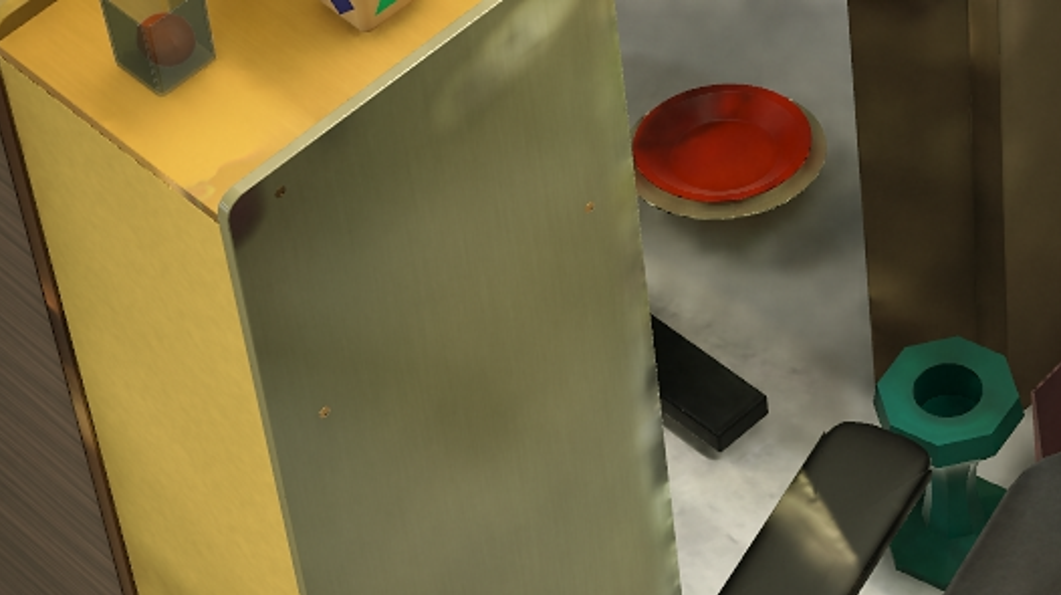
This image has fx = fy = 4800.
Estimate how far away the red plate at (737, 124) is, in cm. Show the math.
True size ≈ 17.9 cm
Edges: (633, 143), (810, 143)
Apparent size = 810 − 633 = 177 px
Depth = focal length × true size ÷ apparent size = 4800 × 17.9 ÷ 177 = 485.4 cm
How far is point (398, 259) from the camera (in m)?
3.67
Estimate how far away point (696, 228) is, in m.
4.80
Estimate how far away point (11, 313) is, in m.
3.94
